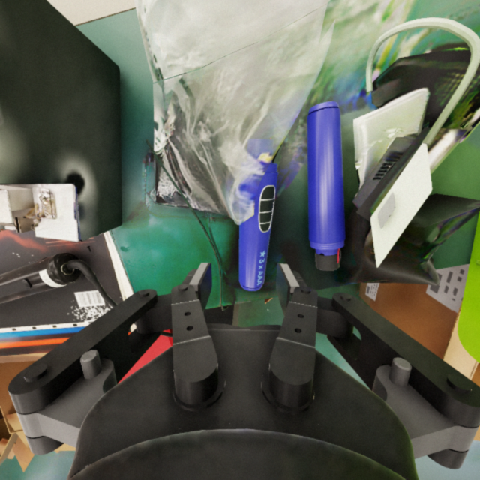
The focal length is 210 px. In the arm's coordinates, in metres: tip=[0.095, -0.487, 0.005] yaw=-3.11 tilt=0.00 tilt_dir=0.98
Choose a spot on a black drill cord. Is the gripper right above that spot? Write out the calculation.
Black drill cord: at (85, 267)
Going straight down, the gripper lands at: (244, 243)
Gap right in the picture: about -0.195 m
Gap up in the picture: about -0.038 m
Picture right, in the arm's axes = (cos(yaw), sin(yaw)) = (cos(-3.11), sin(-3.11)) = (-1.000, -0.032)
Picture up, in the arm's axes = (-sin(yaw), cos(yaw)) = (0.032, -1.000)
Move = gap right * picture right + gap up * picture up = -0.195 * (-1.000, -0.032) + (-0.038) * (0.032, -1.000) = (0.194, 0.044) m
New position = tip + move = (0.095, -0.487) + (0.194, 0.044) = (0.289, -0.443) m
Length of the move = sqrt(0.194^2 + 0.044^2) = 0.199 m
Lined up (within 0.02 m)? 0.199 >= 0.02, so no
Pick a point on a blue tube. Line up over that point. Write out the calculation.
Blue tube: at (324, 212)
Going straight down, the gripper lands at: (244, 243)
Gap right in the picture: about 0.085 m
Gap up in the picture: about 0.035 m
Picture right, in the arm's axes = (cos(yaw), sin(yaw)) = (cos(-3.11), sin(-3.11)) = (-1.000, -0.032)
Picture up, in the arm's axes = (-sin(yaw), cos(yaw)) = (0.032, -1.000)
Move = gap right * picture right + gap up * picture up = 0.085 * (-1.000, -0.032) + 0.035 * (0.032, -1.000) = (-0.084, -0.038) m
New position = tip + move = (0.095, -0.487) + (-0.084, -0.038) = (0.011, -0.525) m
Length of the move = sqrt((-0.084)^2 + (-0.038)^2) = 0.092 m
Lined up before the move (within 0.02 m)? 0.092 >= 0.02, so no
